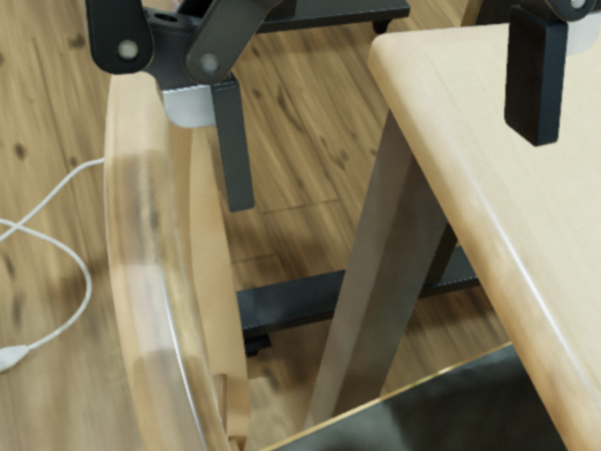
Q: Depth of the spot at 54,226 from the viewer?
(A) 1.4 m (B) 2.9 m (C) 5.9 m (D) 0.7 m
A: (A)
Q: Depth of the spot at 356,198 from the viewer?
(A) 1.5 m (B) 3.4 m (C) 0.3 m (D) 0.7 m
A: (A)
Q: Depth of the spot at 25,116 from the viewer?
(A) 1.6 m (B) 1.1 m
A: (A)
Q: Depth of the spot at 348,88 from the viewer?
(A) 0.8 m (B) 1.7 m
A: (B)
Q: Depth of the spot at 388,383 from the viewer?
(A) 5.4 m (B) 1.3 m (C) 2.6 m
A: (B)
